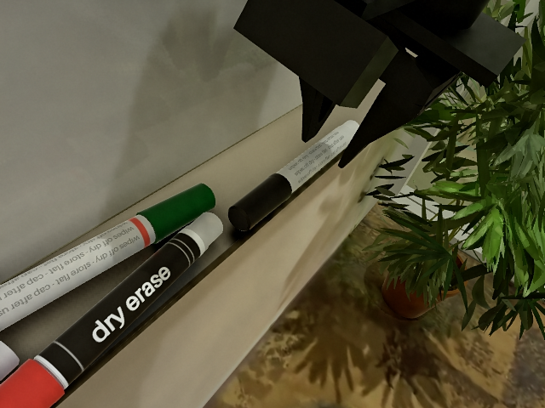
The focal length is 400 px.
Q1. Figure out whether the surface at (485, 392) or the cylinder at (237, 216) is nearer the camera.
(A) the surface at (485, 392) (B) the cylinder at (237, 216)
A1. (B) the cylinder at (237, 216)

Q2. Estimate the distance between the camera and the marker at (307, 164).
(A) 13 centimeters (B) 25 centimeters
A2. (B) 25 centimeters

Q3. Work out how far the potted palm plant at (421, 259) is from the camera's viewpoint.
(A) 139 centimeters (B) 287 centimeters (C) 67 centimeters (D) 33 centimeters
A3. (C) 67 centimeters

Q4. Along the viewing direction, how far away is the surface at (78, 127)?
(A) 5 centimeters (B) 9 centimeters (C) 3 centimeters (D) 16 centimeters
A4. (D) 16 centimeters

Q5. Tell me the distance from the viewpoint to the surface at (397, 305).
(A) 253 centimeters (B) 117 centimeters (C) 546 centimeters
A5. (B) 117 centimeters

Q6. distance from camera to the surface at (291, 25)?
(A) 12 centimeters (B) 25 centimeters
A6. (A) 12 centimeters

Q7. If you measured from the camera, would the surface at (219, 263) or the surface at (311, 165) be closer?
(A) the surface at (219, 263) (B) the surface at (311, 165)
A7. (A) the surface at (219, 263)

